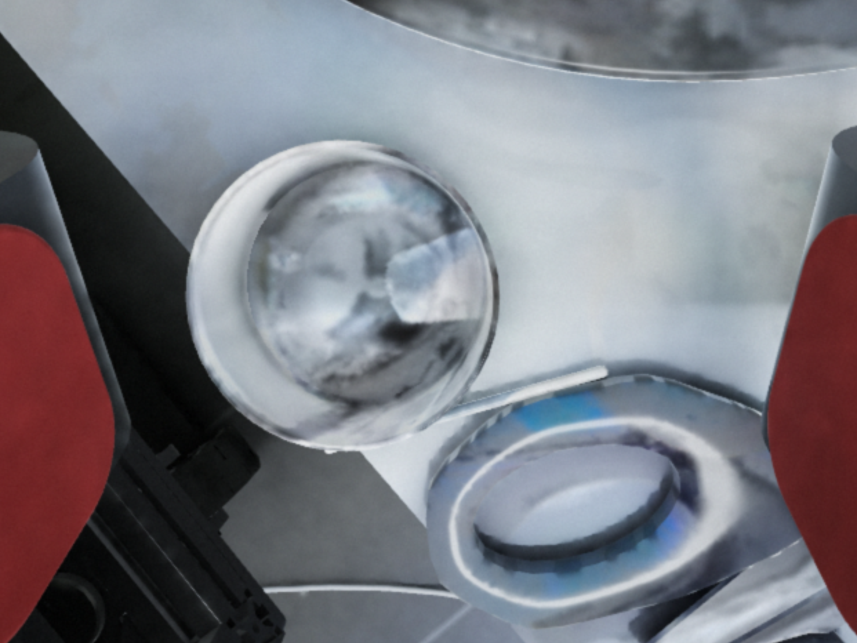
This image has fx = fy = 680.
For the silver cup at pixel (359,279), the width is 43 millimetres.
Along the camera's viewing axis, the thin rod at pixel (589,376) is 109 millimetres out.
